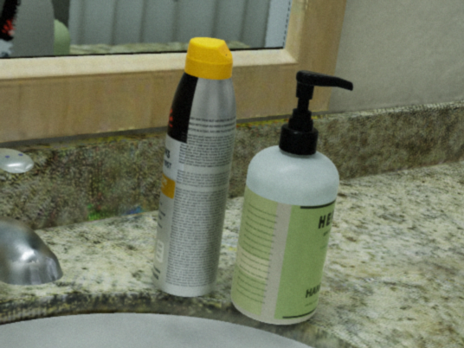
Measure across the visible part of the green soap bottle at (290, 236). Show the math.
Physical span ~ 6.7 cm
Endpoints: (239, 229), (328, 242)
Apparent span = sqrt((328 - 239)**2 + (242 - 229)**2) = 90 px
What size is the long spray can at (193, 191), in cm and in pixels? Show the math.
Physical span ~ 16.9 cm
Endpoints: (182, 295), (207, 78)
Apparent span = sqrt((207 - 182)**2 + (295 - 78)**2) = 218 px
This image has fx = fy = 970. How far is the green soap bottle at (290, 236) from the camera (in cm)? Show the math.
Depth = focal length * physical span / apparent span = 970 * 6.7 / 90 = 72.2 cm
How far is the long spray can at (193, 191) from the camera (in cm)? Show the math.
Depth = focal length * physical span / apparent span = 970 * 16.9 / 218 = 75.2 cm
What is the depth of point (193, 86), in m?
0.698
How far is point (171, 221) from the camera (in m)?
0.731
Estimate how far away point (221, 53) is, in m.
0.694
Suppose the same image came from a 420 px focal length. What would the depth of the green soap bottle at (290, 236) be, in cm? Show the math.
Depth = focal length * physical span / apparent span = 420 * 6.7 / 90 = 31.3 cm
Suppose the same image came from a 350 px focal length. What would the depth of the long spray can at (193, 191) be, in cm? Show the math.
Depth = focal length * physical span / apparent span = 350 * 16.9 / 218 = 27.1 cm
